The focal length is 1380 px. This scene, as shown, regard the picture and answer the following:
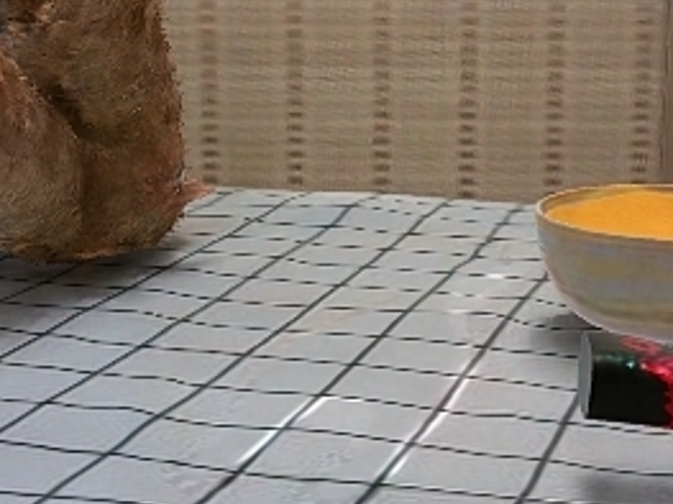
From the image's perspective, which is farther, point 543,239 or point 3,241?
point 3,241

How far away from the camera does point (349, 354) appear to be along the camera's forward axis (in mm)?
568

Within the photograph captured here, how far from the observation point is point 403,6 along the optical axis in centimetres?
100.6

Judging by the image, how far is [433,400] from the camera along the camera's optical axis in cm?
51.7

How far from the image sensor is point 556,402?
1.684 ft

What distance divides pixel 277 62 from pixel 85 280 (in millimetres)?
376

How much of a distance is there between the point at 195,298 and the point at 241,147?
393 millimetres

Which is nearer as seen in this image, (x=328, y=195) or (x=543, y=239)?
(x=543, y=239)

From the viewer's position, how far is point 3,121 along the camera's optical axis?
571mm

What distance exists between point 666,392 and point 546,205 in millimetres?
201

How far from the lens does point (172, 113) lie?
0.71m

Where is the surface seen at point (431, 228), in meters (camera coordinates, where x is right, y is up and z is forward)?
(0.054, 0.013, 0.783)

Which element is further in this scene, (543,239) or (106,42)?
(106,42)

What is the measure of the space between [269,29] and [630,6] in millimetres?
265

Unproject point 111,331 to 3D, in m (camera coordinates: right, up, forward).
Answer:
(-0.097, -0.034, 0.605)

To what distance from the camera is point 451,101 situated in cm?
101.8

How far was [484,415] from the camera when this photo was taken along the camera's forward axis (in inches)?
19.74
